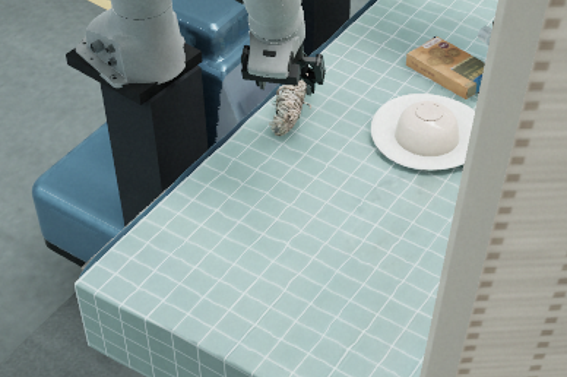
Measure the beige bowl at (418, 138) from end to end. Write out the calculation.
True size ≈ 11.2 cm
Opposite edges: (394, 128), (458, 128)
Size in pixels = 458 - 394 = 64 px
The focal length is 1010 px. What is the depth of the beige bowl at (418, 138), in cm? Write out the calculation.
Depth = focal length · true size / size in pixels = 1010 · 11.2 / 64 = 176.8 cm
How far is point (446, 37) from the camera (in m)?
2.041
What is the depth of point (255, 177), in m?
1.736
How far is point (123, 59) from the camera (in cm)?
186.5
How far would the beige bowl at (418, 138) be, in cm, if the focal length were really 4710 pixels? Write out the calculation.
Depth = focal length · true size / size in pixels = 4710 · 11.2 / 64 = 824.2 cm
